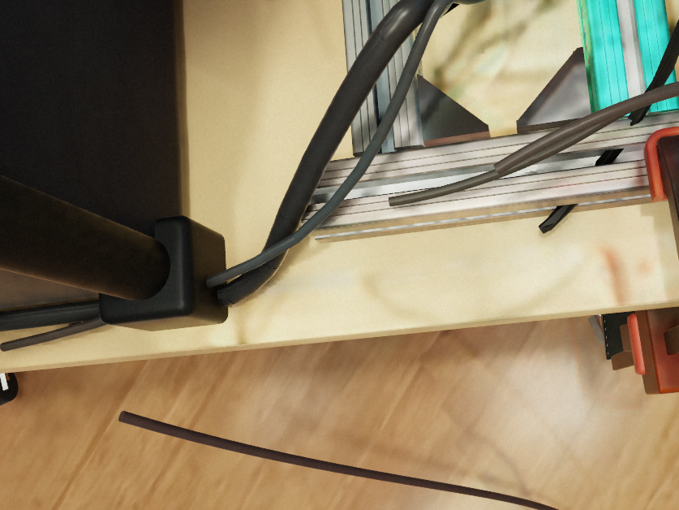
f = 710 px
**Estimate the distance between the camera and pixel 246,7. In centimetres, please.**
46.2 cm

**what's the real distance pixel 246,7 to pixel 53,155
In centimetres, please.**
19.2 cm

**Find out if pixel 555,152 is farther than 20 cm from the camera**
yes

**Tell me how far into the scene pixel 109,29 sits, measured from the camera. In centimetres, please.**
37.9 cm

